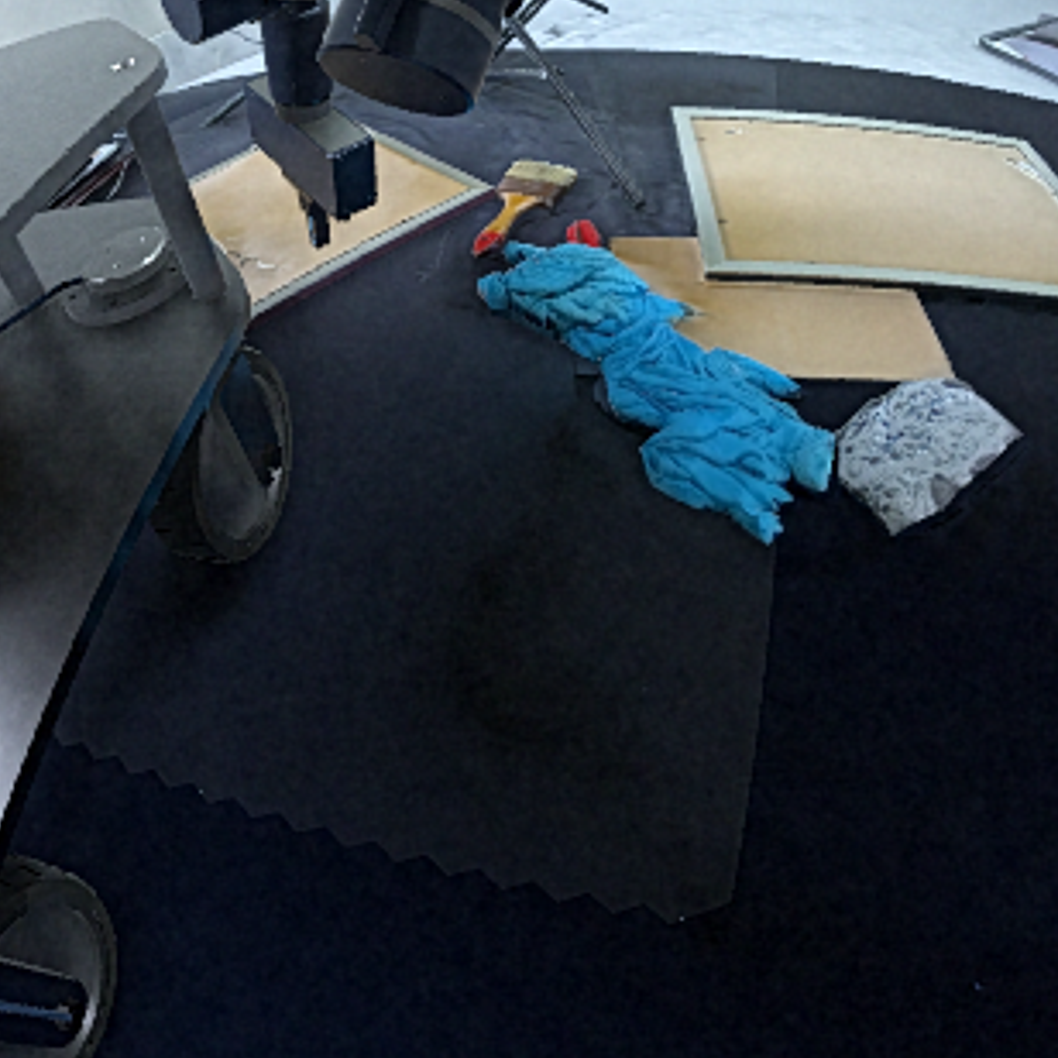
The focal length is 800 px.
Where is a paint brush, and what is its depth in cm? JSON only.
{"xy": [551, 180], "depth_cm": 87.9}
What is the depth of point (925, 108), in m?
1.00
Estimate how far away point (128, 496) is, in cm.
33.5
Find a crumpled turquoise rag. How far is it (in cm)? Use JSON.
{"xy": [530, 293], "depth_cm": 73.5}
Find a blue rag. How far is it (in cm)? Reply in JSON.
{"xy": [750, 451], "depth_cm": 61.4}
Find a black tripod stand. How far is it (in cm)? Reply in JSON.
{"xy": [520, 32], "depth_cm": 88.5}
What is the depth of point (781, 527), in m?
0.58
